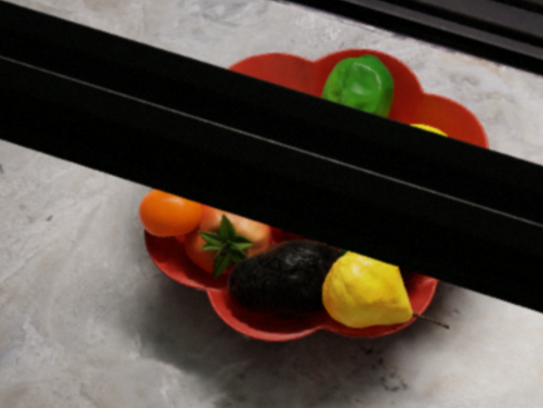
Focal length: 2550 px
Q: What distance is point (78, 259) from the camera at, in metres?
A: ~1.84 m
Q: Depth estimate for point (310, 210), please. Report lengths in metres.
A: ~0.74 m
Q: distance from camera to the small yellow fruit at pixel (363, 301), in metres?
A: ~1.71 m
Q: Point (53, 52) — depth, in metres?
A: ~0.75 m
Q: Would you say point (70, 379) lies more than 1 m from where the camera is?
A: yes
